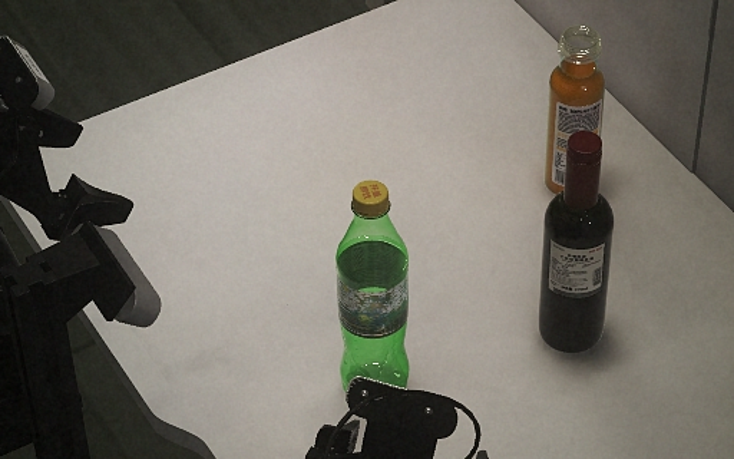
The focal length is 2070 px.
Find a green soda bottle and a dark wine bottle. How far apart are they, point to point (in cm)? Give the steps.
Green soda bottle: pixel (366, 274), depth ≈ 172.3 cm
Dark wine bottle: pixel (577, 261), depth ≈ 180.3 cm
Offset in the image plane ≈ 18.4 cm
Depth offset = 180.3 - 172.3 = 8.0 cm
Straight-line distance = √(offset in the image plane² + depth offset²) = √(18.4² + 8.0²) = 20.1 cm
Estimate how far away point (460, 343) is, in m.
1.902
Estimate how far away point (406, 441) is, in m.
1.461
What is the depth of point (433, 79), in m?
2.167
